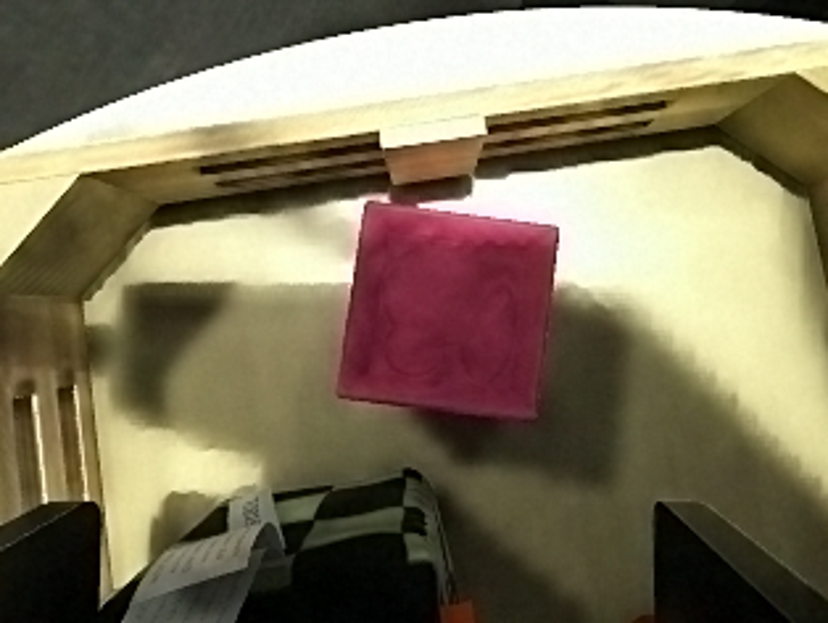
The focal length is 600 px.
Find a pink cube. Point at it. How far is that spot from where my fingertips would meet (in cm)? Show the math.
Where the fingertips would meet: at (380, 547), depth ≈ 8.9 cm
Pink cube: at (436, 341), depth ≈ 16.1 cm
Ahead = object depth − fingertip depth = 16.1 − 8.9 = 7.2 cm
Right of the fingertips ≈ 0.7 cm
Down from the fingertips ≈ -2.0 cm
Straight-line distance = √(ahead² + right² + down²) = √(7.2² + 0.7² + (-2.0)²) = 7.5 cm
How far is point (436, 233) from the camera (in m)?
0.162
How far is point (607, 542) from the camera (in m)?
0.206
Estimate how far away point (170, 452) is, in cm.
20.6
